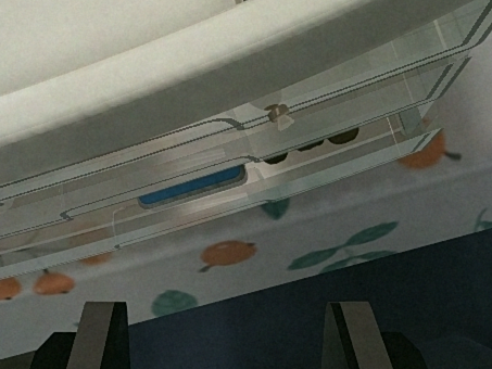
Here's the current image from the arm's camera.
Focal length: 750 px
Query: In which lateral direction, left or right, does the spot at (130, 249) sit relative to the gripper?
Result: Left
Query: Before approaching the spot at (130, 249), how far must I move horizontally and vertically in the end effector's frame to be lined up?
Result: 3.9 centimeters to the left and 9.7 centimeters down
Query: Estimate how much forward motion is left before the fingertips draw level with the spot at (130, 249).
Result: Approx. 19.1 centimeters
